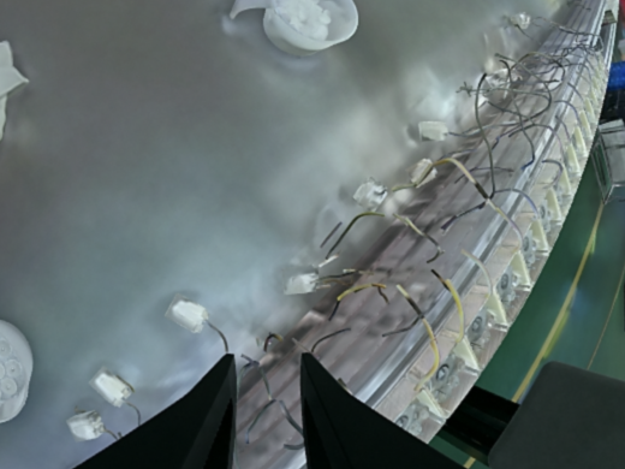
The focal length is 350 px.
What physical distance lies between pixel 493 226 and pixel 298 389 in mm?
220

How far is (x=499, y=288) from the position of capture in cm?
26.9

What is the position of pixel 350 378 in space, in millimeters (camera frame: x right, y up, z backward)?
(30, -105, -242)

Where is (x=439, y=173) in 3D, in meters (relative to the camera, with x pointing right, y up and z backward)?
(0.169, 0.082, -0.444)

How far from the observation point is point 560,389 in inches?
12.91

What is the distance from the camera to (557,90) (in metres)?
0.421

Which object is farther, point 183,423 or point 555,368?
point 555,368

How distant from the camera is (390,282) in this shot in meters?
0.315

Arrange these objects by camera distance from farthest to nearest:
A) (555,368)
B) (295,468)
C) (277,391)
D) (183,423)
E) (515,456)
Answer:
1. (555,368)
2. (515,456)
3. (277,391)
4. (295,468)
5. (183,423)

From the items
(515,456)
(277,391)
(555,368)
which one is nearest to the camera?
(277,391)

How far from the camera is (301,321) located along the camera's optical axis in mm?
355

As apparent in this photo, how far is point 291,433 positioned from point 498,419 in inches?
17.20

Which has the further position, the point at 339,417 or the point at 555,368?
the point at 555,368

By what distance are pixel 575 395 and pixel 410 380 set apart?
0.883 ft

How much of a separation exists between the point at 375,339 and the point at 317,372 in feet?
0.604

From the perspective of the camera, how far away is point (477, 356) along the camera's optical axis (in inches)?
10.48

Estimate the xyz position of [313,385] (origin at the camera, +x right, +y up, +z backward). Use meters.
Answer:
(0.001, -0.036, -0.080)

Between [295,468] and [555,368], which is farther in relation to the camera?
[555,368]

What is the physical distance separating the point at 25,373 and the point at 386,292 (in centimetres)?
31.6

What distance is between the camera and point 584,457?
241mm

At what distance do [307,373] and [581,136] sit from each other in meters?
0.490

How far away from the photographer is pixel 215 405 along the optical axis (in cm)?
7.0

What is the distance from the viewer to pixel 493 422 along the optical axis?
17.96 inches
